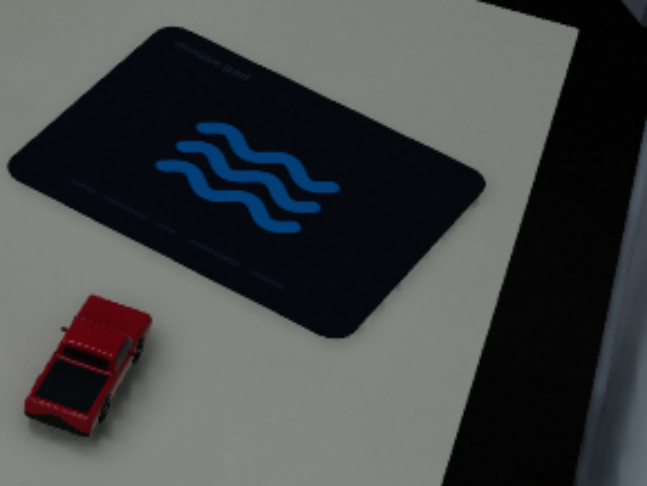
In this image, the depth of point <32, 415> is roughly 183 centimeters.
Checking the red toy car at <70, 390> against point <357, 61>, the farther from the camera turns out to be point <357, 61>.
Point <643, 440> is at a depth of 191 centimeters.
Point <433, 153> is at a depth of 210 centimeters.
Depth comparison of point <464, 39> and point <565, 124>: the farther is point <565, 124>.
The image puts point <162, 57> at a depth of 213 centimeters.
